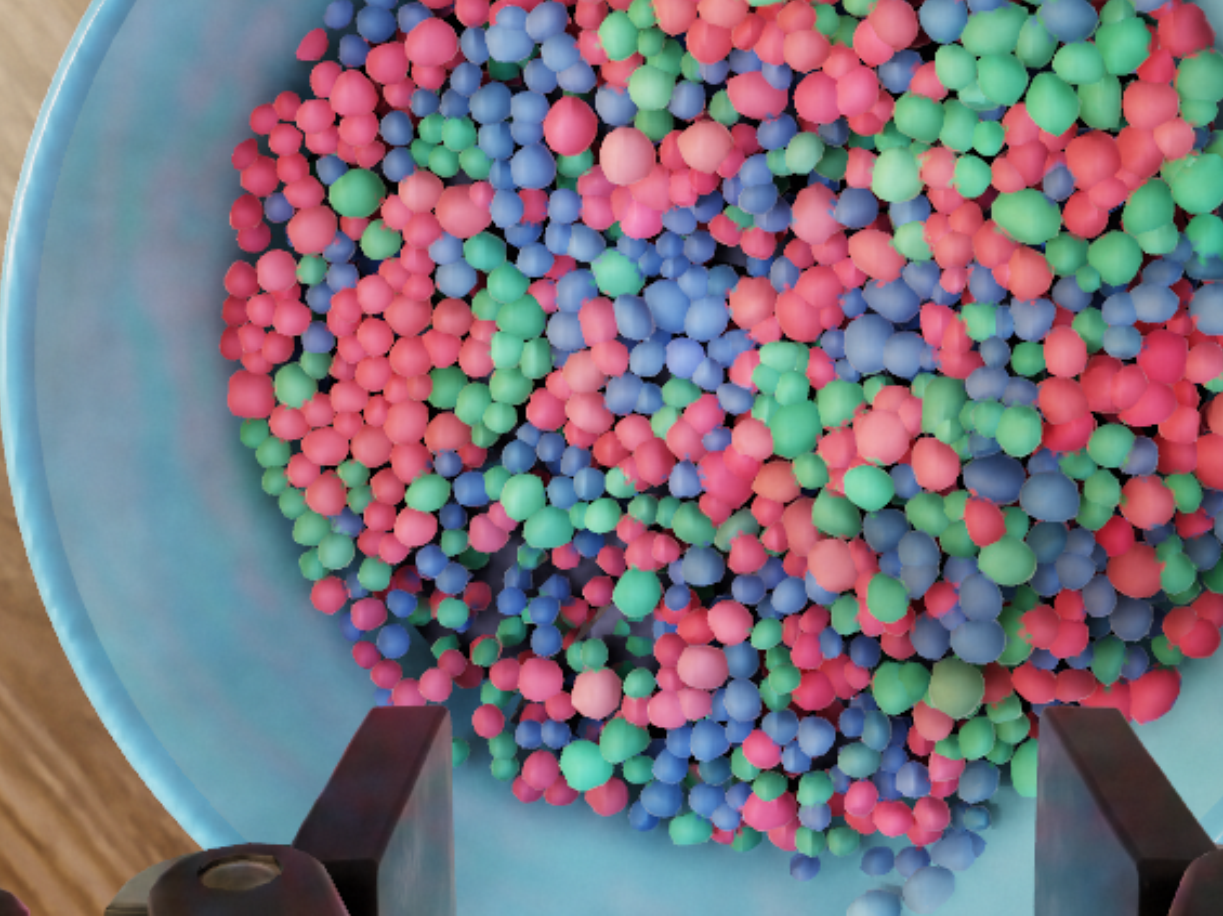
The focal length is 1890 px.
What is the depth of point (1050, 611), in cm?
25.4
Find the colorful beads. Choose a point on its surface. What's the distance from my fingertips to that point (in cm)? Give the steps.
Where the fingertips would meet: pixel (741, 794), depth ≈ 17.3 cm
Colorful beads: pixel (676, 332), depth ≈ 26.7 cm
Ahead = object depth - fingertip depth = 26.7 - 17.3 = 9.4 cm
Right of the fingertips ≈ -0.7 cm
Down from the fingertips ≈ -4.6 cm
Straight-line distance = √(ahead² + right² + down²) = √(9.4² + (-0.7)² + (-4.6)²) = 10.5 cm
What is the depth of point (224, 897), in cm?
12.0
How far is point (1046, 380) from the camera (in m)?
0.25
